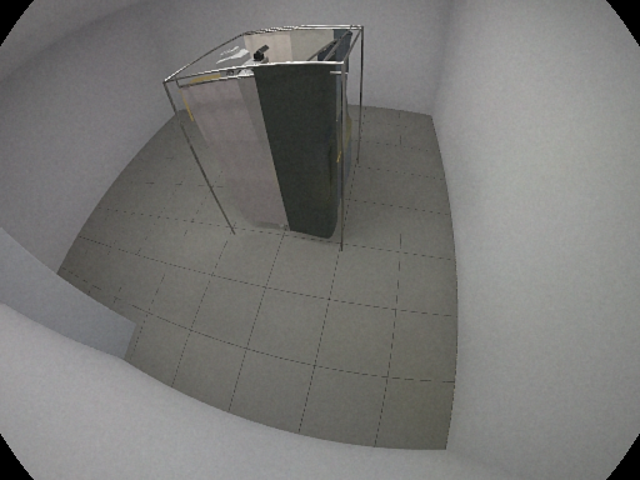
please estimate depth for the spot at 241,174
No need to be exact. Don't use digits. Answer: Two hundred eight centimetres.
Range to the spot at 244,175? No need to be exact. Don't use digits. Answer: Two hundred seven centimetres.
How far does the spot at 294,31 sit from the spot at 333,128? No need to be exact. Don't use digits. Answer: One hundred twenty-seven centimetres.
